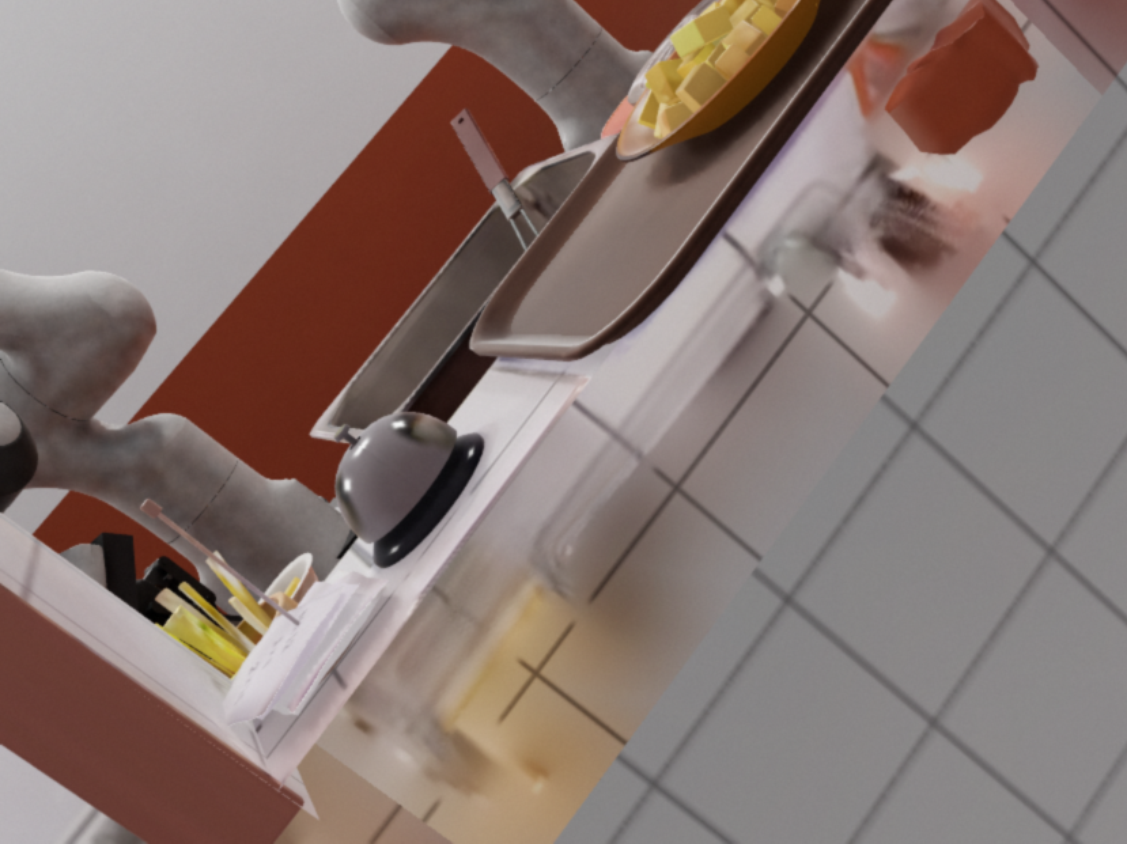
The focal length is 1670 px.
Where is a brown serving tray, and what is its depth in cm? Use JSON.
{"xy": [552, 302], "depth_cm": 103.9}
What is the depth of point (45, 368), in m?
1.604
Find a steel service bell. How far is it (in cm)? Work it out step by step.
Location: (386, 511)
Edge pixels: (346, 522), (440, 420)
Span in the image = √((440 − 346)² + (522 − 420)²) = 139 px
True span ≈ 7.7 cm
Distance from the camera = focal length × true span ÷ span in the image = 1670 × 7.7 ÷ 139 = 92.5 cm
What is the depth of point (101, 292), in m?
1.616
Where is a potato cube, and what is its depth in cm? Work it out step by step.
Location: (700, 37)
Edge pixels: (674, 45), (729, 16)
Span in the image = √((729 − 674)² + (45 − 16)²) = 62 px
True span ≈ 3.8 cm
Distance from the camera = focal length × true span ÷ span in the image = 1670 × 3.8 ÷ 62 = 102.4 cm
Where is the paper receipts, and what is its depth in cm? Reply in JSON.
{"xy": [313, 644], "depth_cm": 87.3}
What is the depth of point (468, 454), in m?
0.936
